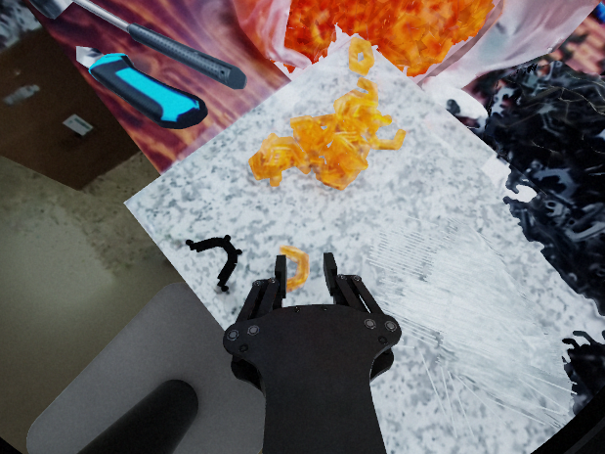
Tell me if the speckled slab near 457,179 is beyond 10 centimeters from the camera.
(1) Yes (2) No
1
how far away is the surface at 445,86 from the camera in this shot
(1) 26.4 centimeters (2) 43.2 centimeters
1
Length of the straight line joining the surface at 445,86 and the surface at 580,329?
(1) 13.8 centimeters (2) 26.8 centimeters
2
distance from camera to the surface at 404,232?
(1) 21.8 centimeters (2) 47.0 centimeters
1
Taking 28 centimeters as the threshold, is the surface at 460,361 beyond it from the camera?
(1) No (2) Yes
1
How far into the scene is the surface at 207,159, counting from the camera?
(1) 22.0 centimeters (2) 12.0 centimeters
1
